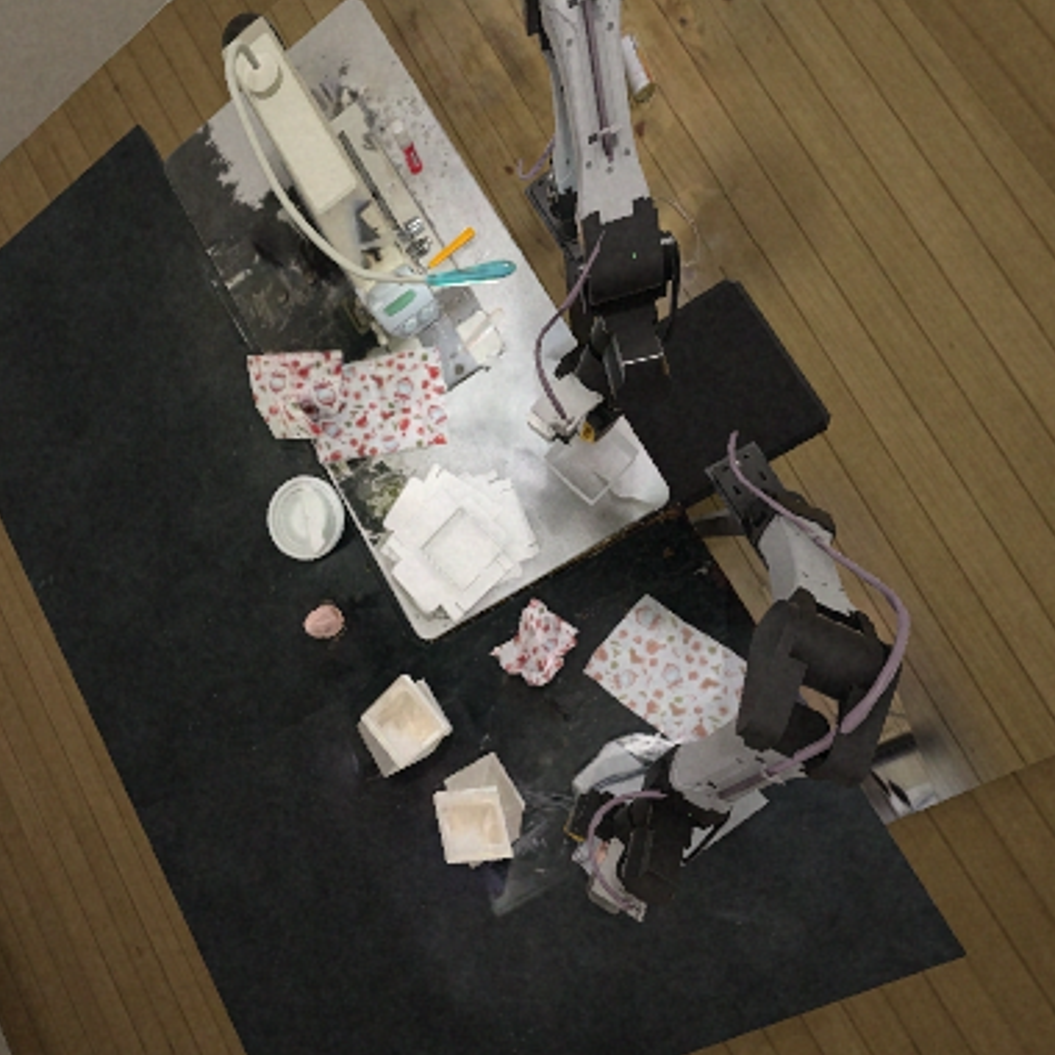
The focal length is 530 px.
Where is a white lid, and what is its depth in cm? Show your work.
Position in the image: (301, 501)
Edges: (305, 478), (305, 560)
Span in the image = 560 − 478 = 82 px
Physical span ≈ 15.2 cm
Distance = focal length × physical span / span in the image = 530 × 15.2 / 82 = 98.2 cm
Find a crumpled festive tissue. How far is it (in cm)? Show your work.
Position in the image: (531, 656)
Edges: (518, 671), (557, 617)
Span in the image = √((557 − 518)² + (671 − 617)²) = 67 px
Physical span ≈ 11.1 cm
Distance = focal length × physical span / span in the image = 530 × 11.1 / 67 = 87.8 cm
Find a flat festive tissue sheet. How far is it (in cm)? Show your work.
Position in the image: (703, 689)
Edges: (640, 716), (703, 633)
Span in the image = √((703 − 640)² + (716 − 633)²) = 104 px
Physical span ≈ 16.7 cm
Distance = focal length × physical span / span in the image = 530 × 16.7 / 104 = 85.1 cm
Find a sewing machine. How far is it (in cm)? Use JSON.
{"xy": [304, 140], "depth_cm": 68.7}
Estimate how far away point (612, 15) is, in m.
0.414
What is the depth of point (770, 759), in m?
0.443
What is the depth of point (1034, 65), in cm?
131.1
